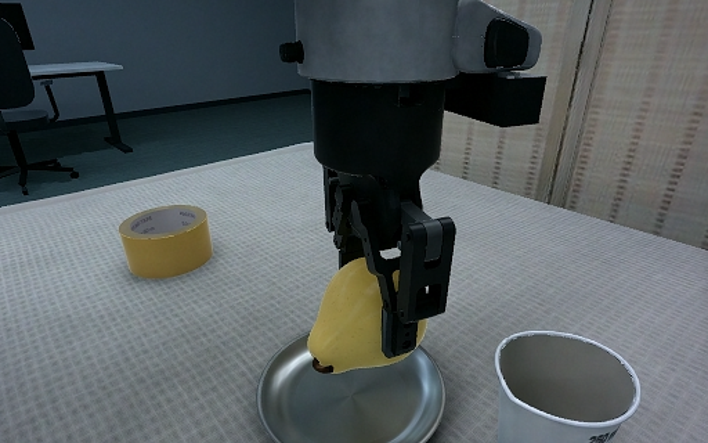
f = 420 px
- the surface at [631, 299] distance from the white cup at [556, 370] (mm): 229
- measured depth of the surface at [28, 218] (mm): 647
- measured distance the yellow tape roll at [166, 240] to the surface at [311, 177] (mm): 370
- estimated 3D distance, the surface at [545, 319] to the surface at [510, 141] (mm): 469
